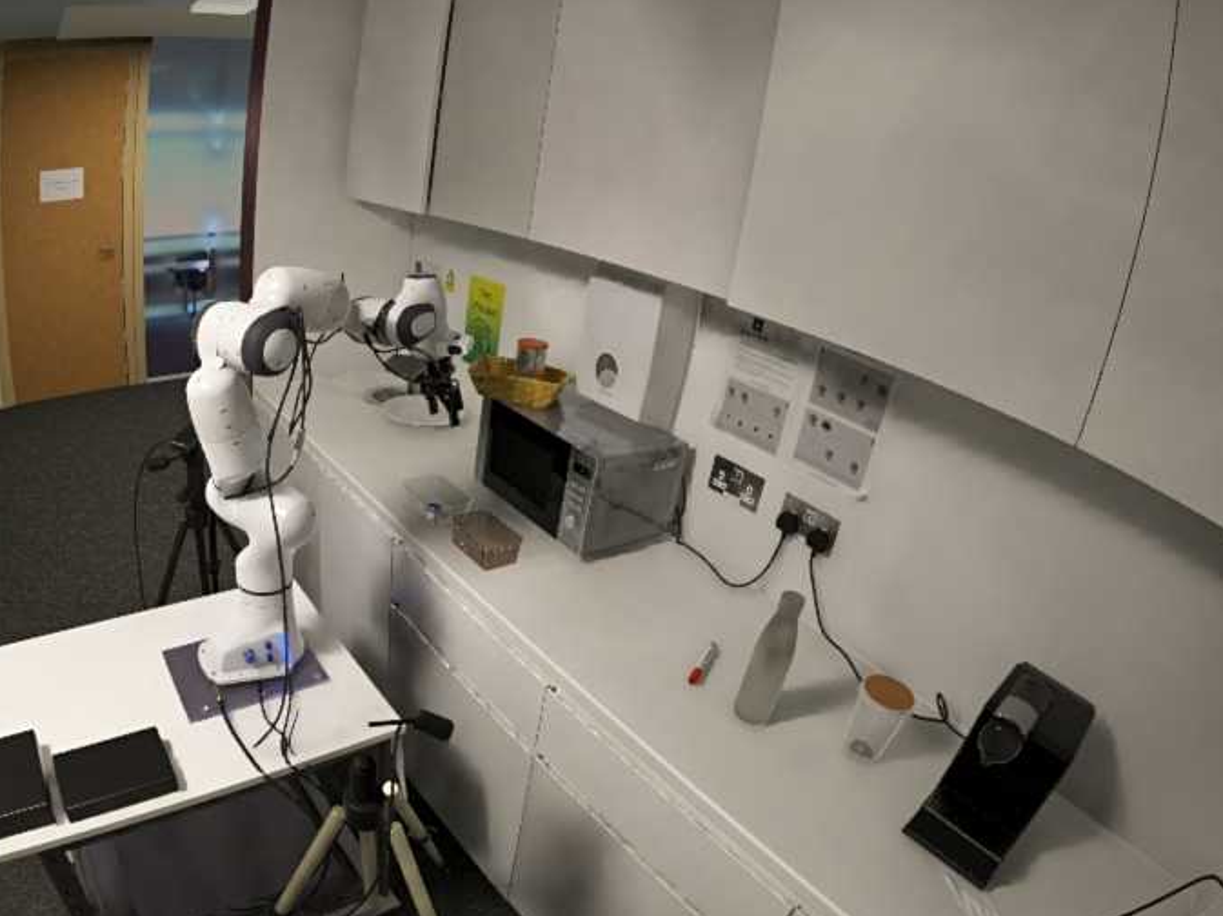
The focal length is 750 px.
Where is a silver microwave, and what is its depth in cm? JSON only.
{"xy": [520, 453], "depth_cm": 172.5}
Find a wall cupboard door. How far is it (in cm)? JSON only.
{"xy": [916, 26], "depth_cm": 77.0}
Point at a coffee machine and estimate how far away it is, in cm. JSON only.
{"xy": [1038, 716], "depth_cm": 93.2}
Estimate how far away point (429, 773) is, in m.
1.892
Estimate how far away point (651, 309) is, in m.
1.549
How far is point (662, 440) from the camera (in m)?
1.662
